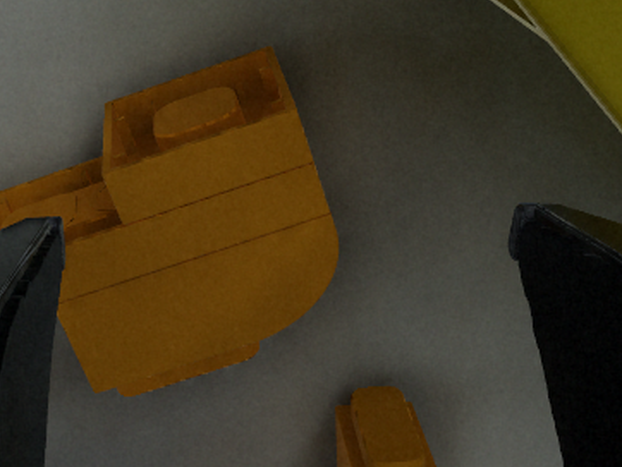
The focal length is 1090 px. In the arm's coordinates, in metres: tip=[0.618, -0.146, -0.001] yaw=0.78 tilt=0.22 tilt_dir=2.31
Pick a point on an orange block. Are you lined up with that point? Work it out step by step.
Orange block: at (169, 275)
Going straight down, the gripper lands at: (238, 24)
Error right in the picture: about -0.013 m
Error up in the picture: about -0.033 m
Picture right, in the arm's axes = (cos(yaw), sin(yaw)) = (cos(0.78), sin(0.78)) = (0.711, 0.703)
Picture up, in the arm's axes = (-sin(yaw), cos(yaw)) = (-0.703, 0.711)
Move = error right * picture right + error up * picture up = -0.013 * (0.711, 0.703) + (-0.033) * (-0.703, 0.711) = (0.014, -0.033) m
New position = tip + move = (0.618, -0.146) + (0.014, -0.033) = (0.632, -0.179) m
Distance to move = sqrt(0.014^2 + (-0.033)^2) = 0.036 m
Lined up (within 0.02 m)? 0.036 >= 0.02, so no
